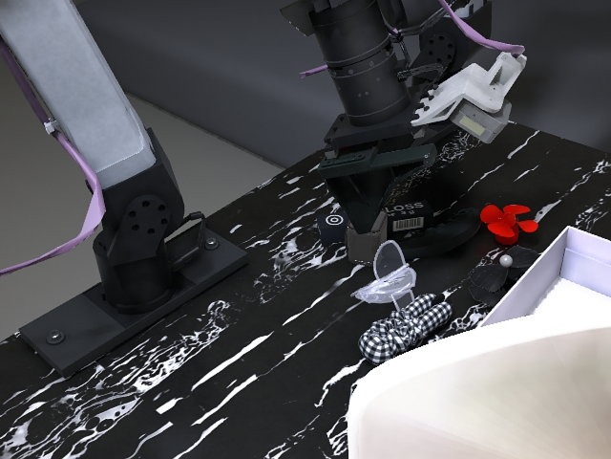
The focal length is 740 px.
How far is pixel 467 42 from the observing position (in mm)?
837

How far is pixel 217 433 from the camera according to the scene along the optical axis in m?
0.571

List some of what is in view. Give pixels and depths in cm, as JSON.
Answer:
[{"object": "red propeller", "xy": [507, 228], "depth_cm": 73.1}, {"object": "gingham scrunchie", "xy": [401, 328], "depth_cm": 62.6}]

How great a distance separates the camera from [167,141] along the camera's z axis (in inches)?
73.79

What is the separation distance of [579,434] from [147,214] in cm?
38.1

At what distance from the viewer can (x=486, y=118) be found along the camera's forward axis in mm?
583

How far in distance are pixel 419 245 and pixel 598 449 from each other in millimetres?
384

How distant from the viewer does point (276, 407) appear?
1.933 feet

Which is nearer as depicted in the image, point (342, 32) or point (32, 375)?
point (342, 32)

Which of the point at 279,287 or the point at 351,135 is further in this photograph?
the point at 279,287

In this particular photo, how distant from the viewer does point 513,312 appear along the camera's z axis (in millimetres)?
623

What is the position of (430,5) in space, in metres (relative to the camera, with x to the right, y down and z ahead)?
(0.100, -0.179, 0.592)

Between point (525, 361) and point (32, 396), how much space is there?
447 millimetres

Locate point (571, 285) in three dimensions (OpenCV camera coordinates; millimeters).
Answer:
(246, 52, 685)

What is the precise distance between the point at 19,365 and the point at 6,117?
155.5cm

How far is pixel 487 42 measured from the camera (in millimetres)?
533

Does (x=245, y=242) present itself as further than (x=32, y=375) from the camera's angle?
Yes

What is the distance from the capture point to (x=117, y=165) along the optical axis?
0.582m
